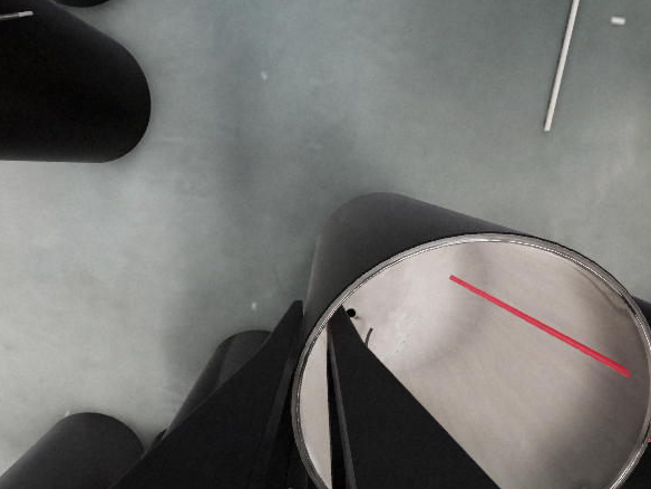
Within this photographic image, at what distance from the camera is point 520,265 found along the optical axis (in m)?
0.126

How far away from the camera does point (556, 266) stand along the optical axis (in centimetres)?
9.5

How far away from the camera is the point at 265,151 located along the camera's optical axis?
0.253 m

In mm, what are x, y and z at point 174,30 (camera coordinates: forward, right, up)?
(233, -111, 156)

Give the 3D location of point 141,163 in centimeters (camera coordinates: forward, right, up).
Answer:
(25.4, -14.6, 6.4)

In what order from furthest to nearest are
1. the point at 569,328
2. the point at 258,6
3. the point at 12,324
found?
the point at 12,324, the point at 258,6, the point at 569,328

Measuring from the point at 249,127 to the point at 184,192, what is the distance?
0.073 m

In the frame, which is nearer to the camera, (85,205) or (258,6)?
(258,6)

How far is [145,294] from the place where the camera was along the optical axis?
0.279m

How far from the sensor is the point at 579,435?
0.103 metres

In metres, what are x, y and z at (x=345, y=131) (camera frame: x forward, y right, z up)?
(0.250, 0.015, 0.088)

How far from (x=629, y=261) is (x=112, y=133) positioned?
1.351 feet

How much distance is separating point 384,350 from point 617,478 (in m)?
0.099

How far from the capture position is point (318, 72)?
0.240 metres

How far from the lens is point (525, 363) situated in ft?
0.438

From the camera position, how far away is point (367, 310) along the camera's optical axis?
0.566ft

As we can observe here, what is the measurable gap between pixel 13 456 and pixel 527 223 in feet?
1.687

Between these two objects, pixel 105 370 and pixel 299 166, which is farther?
pixel 105 370

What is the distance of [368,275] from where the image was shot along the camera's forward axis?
0.078 meters

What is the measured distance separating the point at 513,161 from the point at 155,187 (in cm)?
28.5

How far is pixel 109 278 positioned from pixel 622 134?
0.430 metres

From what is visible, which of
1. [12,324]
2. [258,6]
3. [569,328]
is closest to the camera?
[569,328]

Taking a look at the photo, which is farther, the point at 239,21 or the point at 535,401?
the point at 239,21
